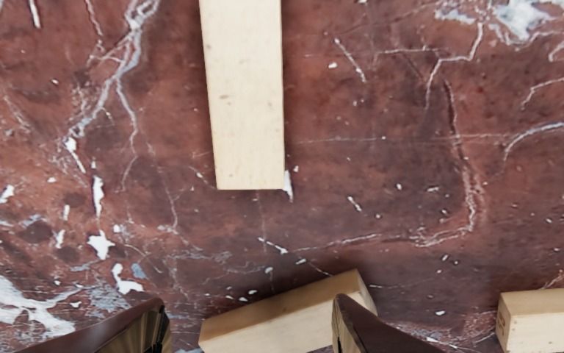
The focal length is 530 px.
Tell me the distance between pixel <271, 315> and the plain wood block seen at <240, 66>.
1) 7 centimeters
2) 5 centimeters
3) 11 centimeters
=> 3) 11 centimeters
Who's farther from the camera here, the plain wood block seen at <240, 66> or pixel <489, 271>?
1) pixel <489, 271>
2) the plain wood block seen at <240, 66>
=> 1) pixel <489, 271>
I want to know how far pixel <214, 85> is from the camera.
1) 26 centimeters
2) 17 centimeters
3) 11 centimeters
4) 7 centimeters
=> 2) 17 centimeters
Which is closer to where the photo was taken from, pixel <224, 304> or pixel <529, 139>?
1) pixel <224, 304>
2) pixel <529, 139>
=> 2) pixel <529, 139>
